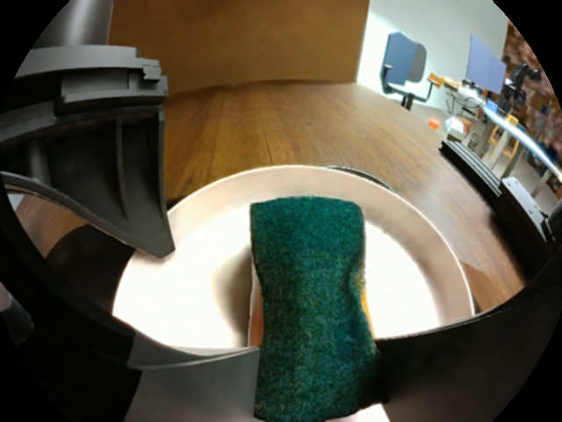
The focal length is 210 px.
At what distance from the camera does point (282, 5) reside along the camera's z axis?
28.9 centimetres

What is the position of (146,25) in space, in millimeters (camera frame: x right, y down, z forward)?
(-296, -408, 247)

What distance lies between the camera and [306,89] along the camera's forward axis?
1.226ft

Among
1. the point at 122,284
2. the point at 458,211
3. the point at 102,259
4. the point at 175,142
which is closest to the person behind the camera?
the point at 122,284

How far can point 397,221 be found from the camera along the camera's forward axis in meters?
0.122

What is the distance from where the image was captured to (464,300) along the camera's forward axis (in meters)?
0.072

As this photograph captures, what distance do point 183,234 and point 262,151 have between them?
11.8 centimetres

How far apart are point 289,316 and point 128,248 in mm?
124

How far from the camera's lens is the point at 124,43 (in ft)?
0.845

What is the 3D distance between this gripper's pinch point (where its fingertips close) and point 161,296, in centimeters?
8.3

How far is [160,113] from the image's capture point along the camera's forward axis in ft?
0.250

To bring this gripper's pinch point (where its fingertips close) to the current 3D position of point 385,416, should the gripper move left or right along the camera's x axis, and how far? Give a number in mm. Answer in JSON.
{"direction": "right", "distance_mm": 36}

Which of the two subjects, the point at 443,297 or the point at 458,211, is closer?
the point at 443,297

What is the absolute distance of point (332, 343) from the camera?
58 millimetres

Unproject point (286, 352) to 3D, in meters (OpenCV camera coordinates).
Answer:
(0.002, 0.046, 0.055)

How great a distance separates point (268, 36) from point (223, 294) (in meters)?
0.503

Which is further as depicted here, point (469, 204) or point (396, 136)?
point (396, 136)

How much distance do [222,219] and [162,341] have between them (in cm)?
8.4

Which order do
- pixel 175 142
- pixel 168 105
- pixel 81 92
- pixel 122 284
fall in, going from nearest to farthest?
pixel 81 92 < pixel 122 284 < pixel 175 142 < pixel 168 105

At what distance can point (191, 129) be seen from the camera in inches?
9.53

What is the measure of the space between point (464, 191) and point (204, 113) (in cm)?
37.1

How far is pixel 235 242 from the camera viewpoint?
12.0 centimetres

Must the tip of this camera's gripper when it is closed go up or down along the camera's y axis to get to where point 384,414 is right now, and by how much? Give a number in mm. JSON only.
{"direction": "down", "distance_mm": 33}

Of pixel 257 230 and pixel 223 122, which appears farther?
pixel 223 122

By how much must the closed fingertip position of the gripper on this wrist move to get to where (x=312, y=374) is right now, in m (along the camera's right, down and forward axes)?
(-0.003, -0.011, -0.024)

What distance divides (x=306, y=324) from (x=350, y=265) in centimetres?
3.2

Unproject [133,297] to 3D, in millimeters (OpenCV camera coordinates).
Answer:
(-77, 45, 81)
